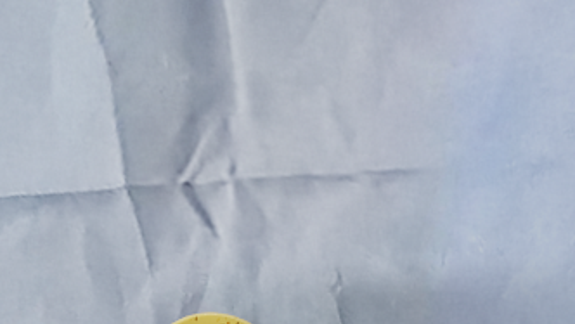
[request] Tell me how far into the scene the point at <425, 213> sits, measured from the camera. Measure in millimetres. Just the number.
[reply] 212
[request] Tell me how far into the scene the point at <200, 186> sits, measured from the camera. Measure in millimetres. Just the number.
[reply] 207
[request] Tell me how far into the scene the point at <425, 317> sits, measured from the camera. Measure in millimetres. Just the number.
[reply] 212
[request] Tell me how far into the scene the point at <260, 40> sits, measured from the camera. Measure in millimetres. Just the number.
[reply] 208
